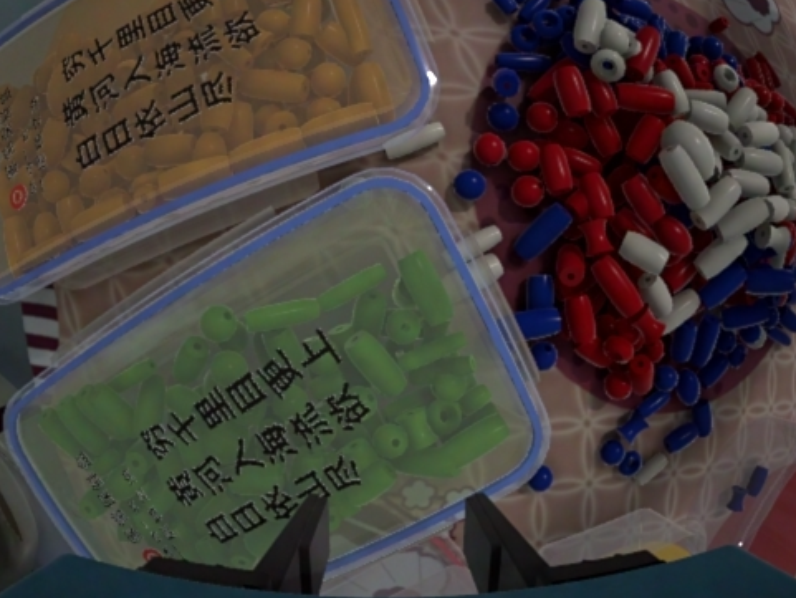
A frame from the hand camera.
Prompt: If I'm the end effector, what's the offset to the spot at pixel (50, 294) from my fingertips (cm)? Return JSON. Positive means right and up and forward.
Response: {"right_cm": -20.4, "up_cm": 9.0, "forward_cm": 6.6}

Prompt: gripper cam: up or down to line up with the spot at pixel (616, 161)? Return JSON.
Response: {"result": "up"}

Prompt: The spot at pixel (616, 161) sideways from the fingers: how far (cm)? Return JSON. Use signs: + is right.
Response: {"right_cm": 13.0}

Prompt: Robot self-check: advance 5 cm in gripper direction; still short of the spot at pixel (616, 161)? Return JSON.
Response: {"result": true}

